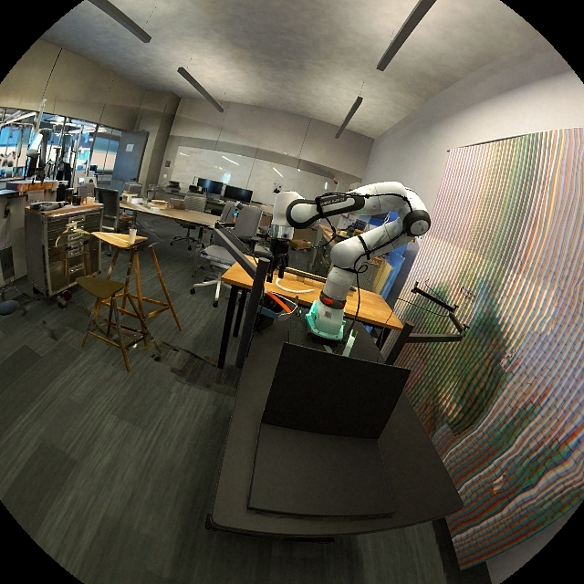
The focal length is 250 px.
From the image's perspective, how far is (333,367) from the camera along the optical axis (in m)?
0.551

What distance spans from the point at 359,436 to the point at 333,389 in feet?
0.608

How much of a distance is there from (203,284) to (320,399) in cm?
235.2

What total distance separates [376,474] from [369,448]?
0.277ft

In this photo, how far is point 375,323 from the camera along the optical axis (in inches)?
57.87

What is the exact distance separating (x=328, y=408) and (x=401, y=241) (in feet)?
2.186

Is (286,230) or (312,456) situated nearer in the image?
(312,456)

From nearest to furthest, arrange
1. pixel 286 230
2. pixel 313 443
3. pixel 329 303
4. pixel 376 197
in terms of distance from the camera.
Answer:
pixel 313 443 → pixel 376 197 → pixel 286 230 → pixel 329 303

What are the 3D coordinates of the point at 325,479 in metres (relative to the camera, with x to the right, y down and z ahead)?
(0.076, 0.426, 0.446)

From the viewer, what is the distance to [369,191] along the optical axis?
2.445ft

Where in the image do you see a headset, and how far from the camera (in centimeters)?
(272, 301), 102.5 centimeters

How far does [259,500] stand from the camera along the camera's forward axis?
366mm

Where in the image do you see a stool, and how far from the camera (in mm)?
(118, 239), 1490 mm

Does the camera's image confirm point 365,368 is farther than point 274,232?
No

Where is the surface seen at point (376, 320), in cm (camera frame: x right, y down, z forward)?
(52.5, 17.9, 146.9)

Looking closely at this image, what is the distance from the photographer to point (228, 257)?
2.483 metres

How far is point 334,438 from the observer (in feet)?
1.870

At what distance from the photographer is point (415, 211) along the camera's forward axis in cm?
73.5

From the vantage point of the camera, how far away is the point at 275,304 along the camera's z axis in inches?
42.16
